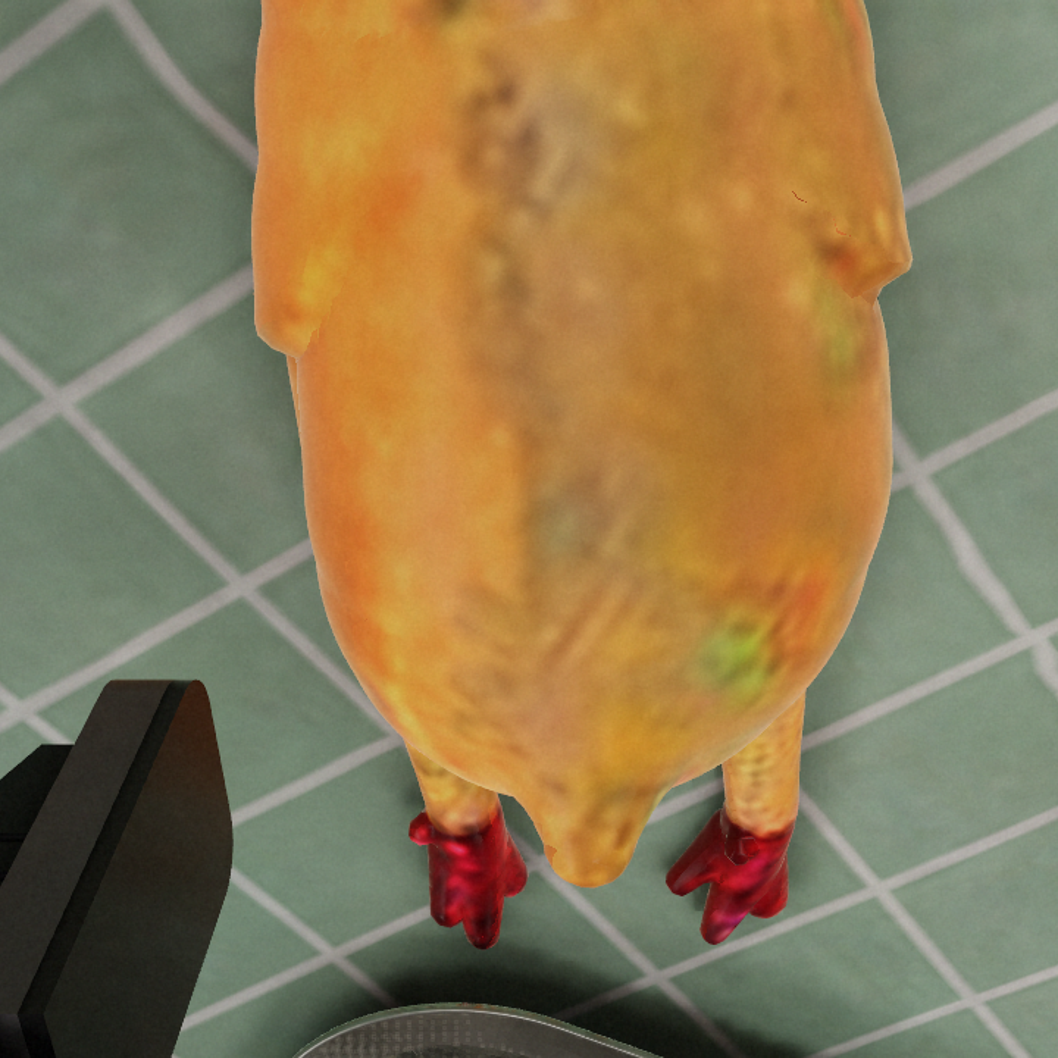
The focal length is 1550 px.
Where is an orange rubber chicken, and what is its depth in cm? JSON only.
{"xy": [476, 290], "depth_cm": 14.4}
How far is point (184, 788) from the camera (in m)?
0.122
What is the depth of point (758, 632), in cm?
16.2
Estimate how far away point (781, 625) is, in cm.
16.4
